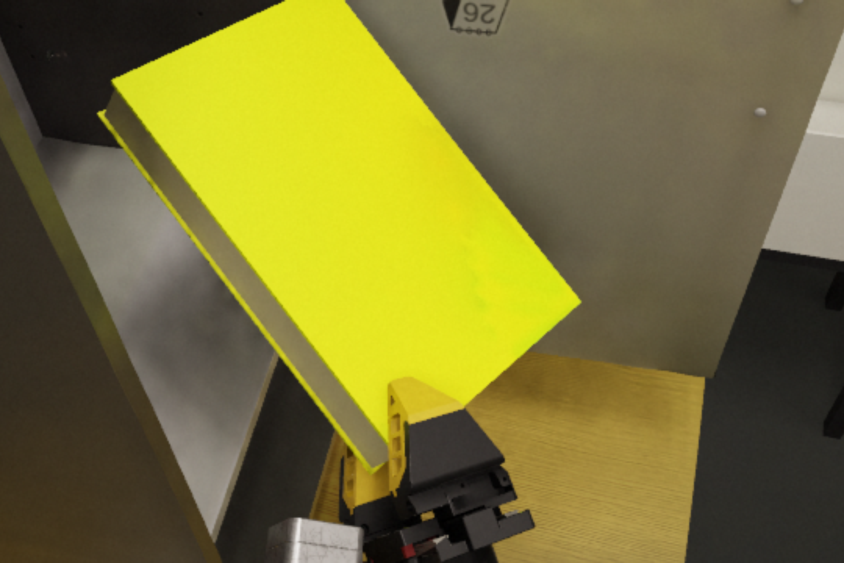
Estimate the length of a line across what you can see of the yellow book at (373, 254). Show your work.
True span ≈ 26.3 cm
Edges: (208, 36), (478, 392)
Span in pixels = √((478 − 208)² + (392 − 36)²) = 447 px
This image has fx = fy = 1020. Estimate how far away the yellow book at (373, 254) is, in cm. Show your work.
Distance = focal length × true span ÷ span in pixels = 1020 × 26.3 ÷ 447 = 60.0 cm
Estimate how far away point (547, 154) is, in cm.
79.2
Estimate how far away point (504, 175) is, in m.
0.822
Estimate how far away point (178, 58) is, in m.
0.591
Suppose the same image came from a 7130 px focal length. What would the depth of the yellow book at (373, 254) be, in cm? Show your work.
Distance = focal length × true span ÷ span in pixels = 7130 × 26.3 ÷ 447 = 419.5 cm
